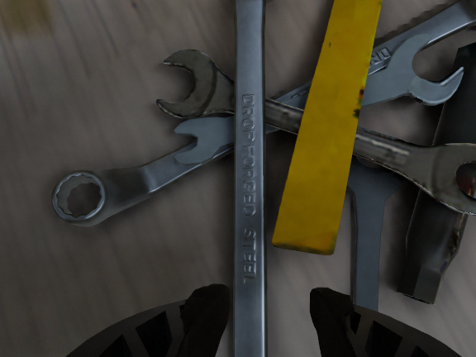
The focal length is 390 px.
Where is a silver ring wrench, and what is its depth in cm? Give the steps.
Pixel: (253, 312)
Edges: (233, 178), (265, 178)
Span in the image = 265 − 233 = 32 px
Real span ≈ 1.4 cm
Distance from the camera = focal length × real span / span in the image = 390 × 1.4 / 32 = 17.1 cm
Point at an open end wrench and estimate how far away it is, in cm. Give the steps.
Pixel: (398, 86)
Edges: (388, 62), (429, 105)
Span in the image = √((429 − 388)² + (105 − 62)²) = 59 px
Real span ≈ 2.7 cm
Distance from the camera = focal length × real span / span in the image = 390 × 2.7 / 59 = 17.8 cm
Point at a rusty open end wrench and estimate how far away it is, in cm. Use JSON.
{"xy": [423, 170], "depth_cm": 16.0}
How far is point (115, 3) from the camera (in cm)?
21.2
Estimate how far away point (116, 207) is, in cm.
17.0
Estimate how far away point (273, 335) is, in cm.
17.1
